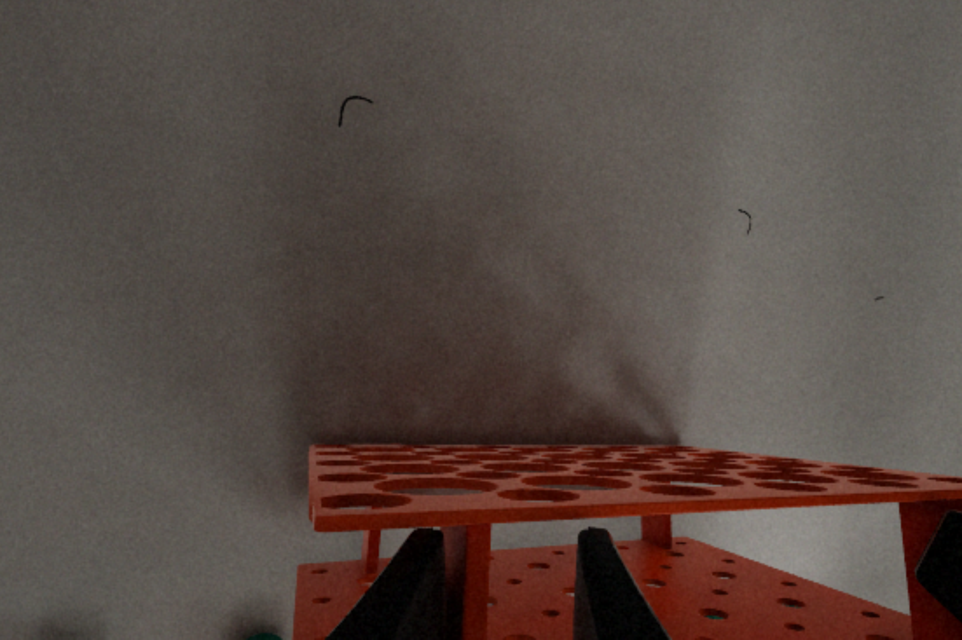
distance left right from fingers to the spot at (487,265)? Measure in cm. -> left by 1.9 cm
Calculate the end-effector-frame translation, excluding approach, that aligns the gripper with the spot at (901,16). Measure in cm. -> right by 20.9 cm and up by 15.1 cm
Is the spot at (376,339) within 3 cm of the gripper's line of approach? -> no
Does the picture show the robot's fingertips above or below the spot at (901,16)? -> below
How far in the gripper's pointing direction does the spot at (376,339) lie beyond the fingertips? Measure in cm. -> about 14.3 cm
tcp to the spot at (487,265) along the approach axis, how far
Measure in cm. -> about 16.2 cm
